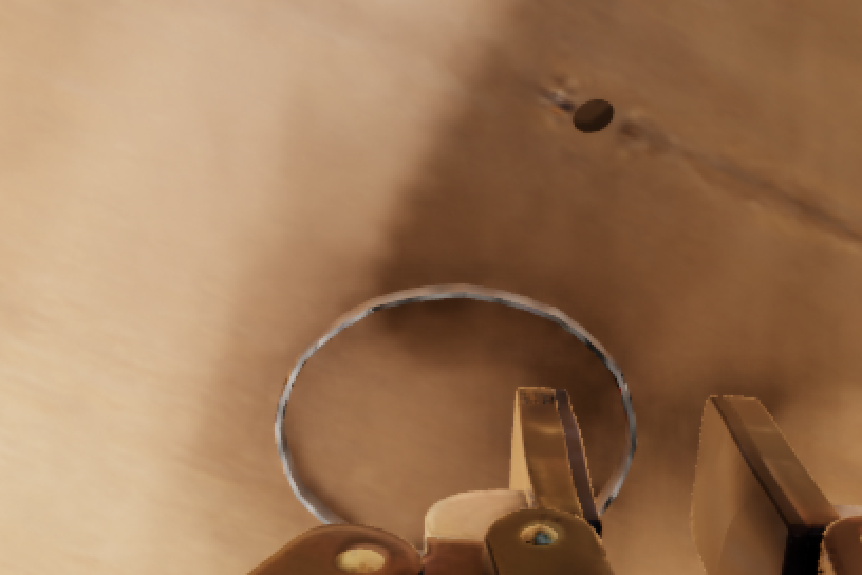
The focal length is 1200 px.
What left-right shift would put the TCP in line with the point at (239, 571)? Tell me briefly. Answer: Should be 0.057 meters left.
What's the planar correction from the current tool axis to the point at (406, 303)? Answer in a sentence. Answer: It's 0.031 meters left and 0.020 meters up.
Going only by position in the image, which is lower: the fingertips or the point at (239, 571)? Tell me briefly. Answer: In the image, the point at (239, 571) appears lower than the fingertips.
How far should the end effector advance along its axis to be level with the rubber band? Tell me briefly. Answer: 0.008 meters ahead.
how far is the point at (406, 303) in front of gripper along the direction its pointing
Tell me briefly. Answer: Around 0.007 meters to go.
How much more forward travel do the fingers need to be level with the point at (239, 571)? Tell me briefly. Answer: Roughly 0.012 meters ahead of the tips.
